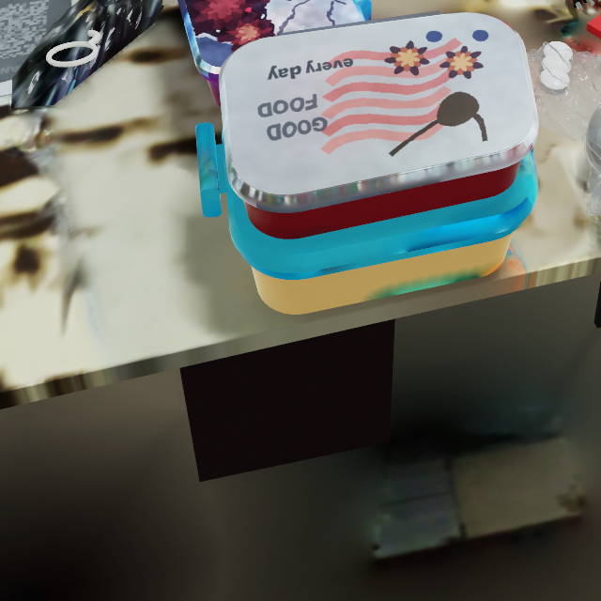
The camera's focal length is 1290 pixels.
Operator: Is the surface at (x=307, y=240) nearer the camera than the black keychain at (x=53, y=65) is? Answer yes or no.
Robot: yes
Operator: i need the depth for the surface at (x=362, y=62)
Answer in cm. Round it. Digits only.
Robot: 80
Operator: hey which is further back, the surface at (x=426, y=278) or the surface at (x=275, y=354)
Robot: surface at (x=275, y=354)
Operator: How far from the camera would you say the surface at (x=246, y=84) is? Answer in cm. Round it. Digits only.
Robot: 79
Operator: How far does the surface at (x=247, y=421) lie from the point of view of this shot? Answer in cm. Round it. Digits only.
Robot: 158
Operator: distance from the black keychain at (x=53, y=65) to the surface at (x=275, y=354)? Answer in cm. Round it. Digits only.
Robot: 61
